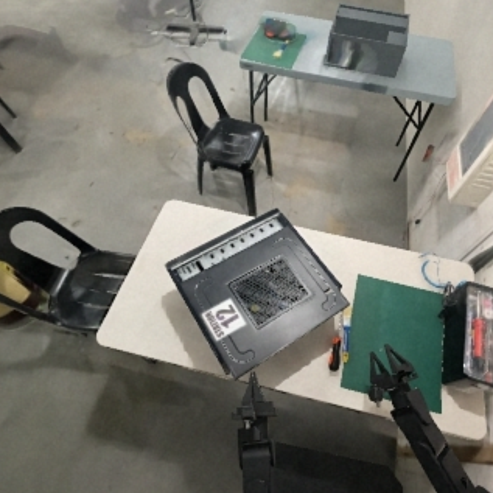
**Question:** Please compare the grey rectangular box at pixel 347,48 and the black computer tower case at pixel 223,251 and say which is nearer to the camera. Tell me briefly.
**Answer:** The black computer tower case.

**Question:** the grey rectangular box at pixel 347,48 broader than 8.3 inches
**Answer:** yes

**Question:** Can you tell whether the black vented panel is broader than 36 inches?
**Answer:** no

